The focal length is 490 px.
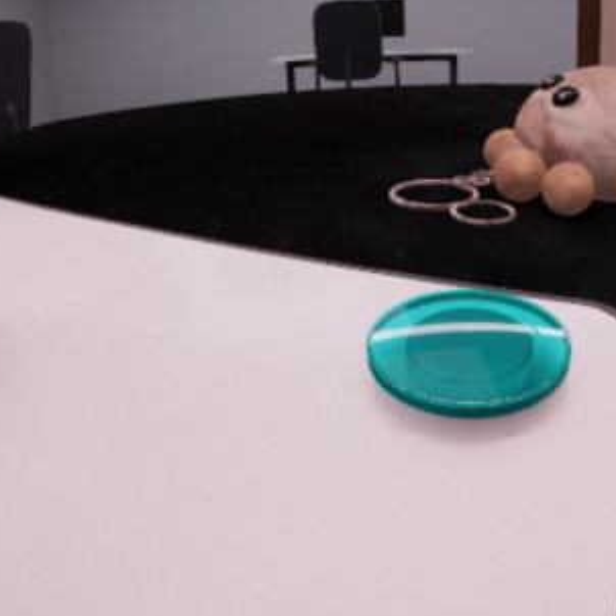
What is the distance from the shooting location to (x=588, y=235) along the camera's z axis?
0.119m

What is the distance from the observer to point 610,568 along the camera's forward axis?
0.040 m

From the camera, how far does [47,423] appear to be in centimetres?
7.4

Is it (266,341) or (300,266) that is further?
(300,266)

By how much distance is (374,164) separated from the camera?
209mm

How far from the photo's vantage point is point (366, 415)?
70mm

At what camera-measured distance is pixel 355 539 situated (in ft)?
0.169

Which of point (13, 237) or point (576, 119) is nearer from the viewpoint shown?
point (576, 119)

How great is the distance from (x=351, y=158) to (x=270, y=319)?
148 mm

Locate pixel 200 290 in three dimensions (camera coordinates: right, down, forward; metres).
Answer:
(-0.024, -0.003, 0.110)

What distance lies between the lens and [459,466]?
0.191 feet

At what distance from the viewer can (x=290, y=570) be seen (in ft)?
0.161

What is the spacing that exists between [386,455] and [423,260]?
0.221 feet

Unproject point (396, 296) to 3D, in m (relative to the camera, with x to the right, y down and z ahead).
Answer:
(0.018, -0.002, 0.098)

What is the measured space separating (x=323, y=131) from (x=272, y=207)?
0.150 meters

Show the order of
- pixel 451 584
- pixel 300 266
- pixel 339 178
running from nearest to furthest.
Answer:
pixel 451 584
pixel 300 266
pixel 339 178

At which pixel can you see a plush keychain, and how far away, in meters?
(572, 151), 0.133 meters
